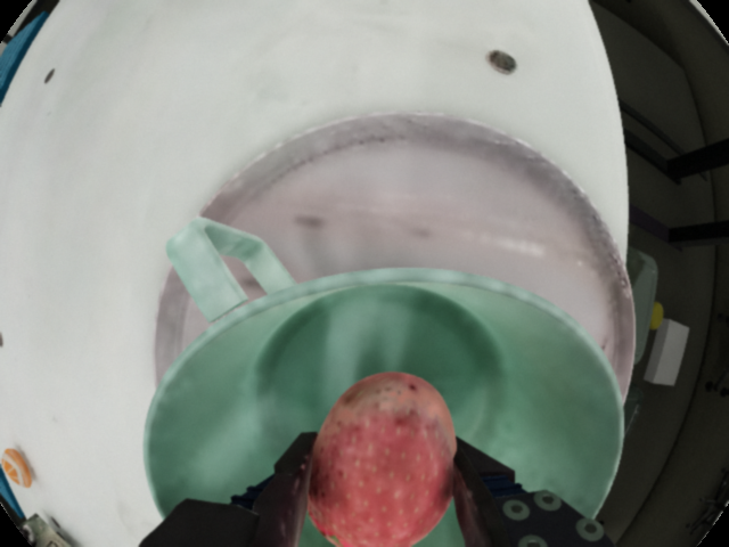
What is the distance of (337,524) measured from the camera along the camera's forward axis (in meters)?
0.061

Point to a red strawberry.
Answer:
(368, 452)

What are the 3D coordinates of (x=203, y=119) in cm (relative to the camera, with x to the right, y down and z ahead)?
(-9.3, -8.9, 13.8)

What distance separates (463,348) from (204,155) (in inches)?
6.58

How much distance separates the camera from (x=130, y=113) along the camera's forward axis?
13.8 cm

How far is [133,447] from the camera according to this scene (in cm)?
14.0

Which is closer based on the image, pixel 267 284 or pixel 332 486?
pixel 332 486

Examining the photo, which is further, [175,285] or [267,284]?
[175,285]

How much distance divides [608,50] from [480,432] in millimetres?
1562

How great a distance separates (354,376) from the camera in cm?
13.0

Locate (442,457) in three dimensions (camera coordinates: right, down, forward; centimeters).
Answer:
(2.2, 5.1, 7.0)

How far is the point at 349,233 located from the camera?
13.4 centimetres

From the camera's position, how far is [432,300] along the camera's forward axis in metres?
0.126

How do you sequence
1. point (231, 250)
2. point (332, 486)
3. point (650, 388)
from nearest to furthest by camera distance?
point (332, 486) < point (231, 250) < point (650, 388)

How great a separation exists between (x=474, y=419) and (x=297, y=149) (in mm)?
157

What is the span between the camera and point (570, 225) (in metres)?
0.134

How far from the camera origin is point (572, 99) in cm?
13.7

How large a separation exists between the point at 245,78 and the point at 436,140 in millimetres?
116
